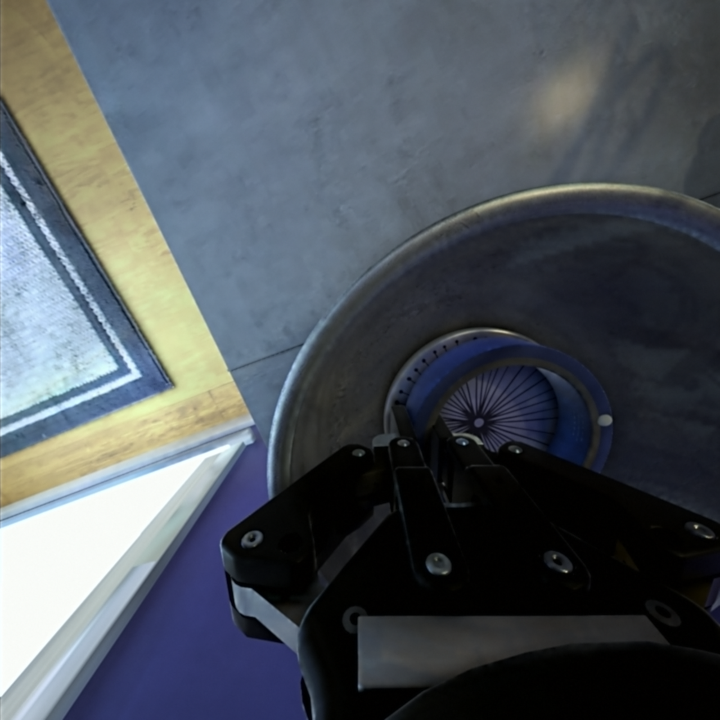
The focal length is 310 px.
- Which is more close to camera, the point at 244,687 or the point at 381,136?
= point at 381,136
- Along the optical axis, what's the offset from the point at 282,613 to the point at 654,124 in inches? Digits only.
= 3.1
- Camera distance of the point at 430,421 in inches? Digits only.
= 5.6
